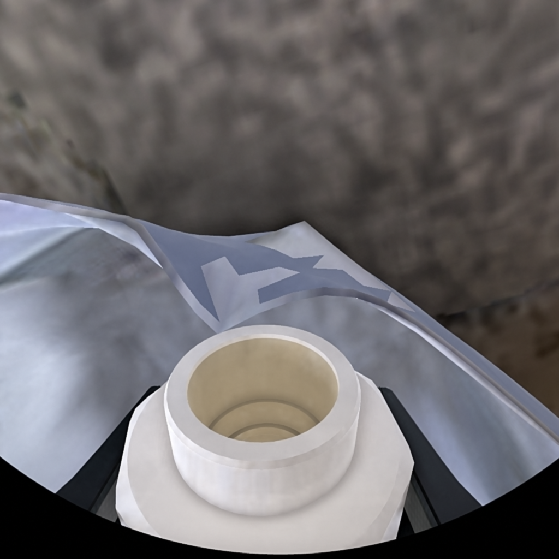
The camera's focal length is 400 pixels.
Measured from the camera, the spot at <368, 467> is 8.0 cm away.
The spot at <343, 339> has a depth from the camera of 14.7 cm.
The distance from the camera to the spot at <172, 321> is 14.5 cm.
The depth of the spot at <439, 356> is 13.6 cm.
distance from the spot at <368, 467> to the spot at <384, 489> is roughly 0.5 cm
From the look of it, the spot at <171, 505> is 7.3 cm from the camera.
The distance from the spot at <33, 449> to the spot at <172, 321> is 6.0 cm.
The depth at the spot at <384, 489> is 7.5 cm.
